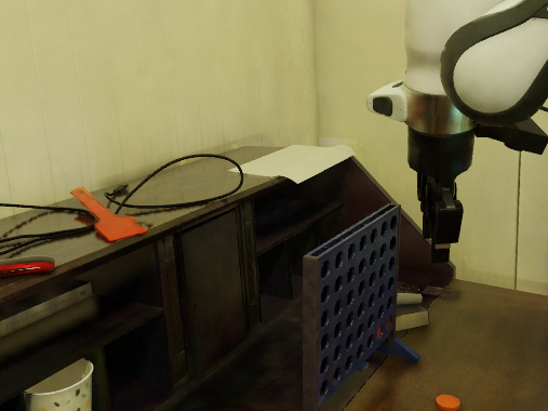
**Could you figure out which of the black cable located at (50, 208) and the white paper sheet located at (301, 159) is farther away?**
white paper sheet

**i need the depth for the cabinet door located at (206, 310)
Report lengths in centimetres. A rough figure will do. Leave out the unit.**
97

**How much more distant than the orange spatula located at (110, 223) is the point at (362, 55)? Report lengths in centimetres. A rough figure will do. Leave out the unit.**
91

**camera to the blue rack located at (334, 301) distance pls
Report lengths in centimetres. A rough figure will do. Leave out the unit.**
77

